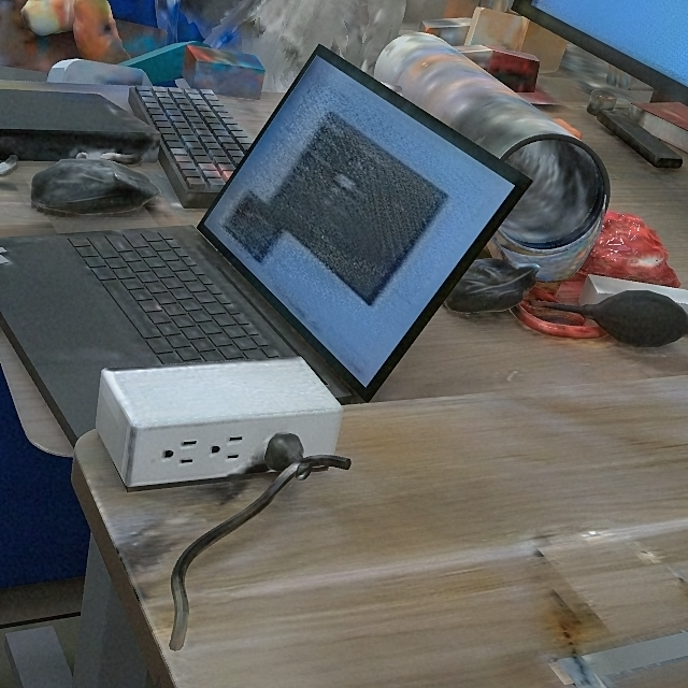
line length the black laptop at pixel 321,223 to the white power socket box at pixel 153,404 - 347 millimetres
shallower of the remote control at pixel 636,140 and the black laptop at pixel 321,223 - The black laptop
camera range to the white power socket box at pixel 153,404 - 741 millimetres
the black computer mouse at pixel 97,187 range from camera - 1168 millimetres
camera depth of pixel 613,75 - 2046 millimetres
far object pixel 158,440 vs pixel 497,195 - Pixel 497,195
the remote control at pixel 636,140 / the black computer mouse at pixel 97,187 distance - 839 millimetres
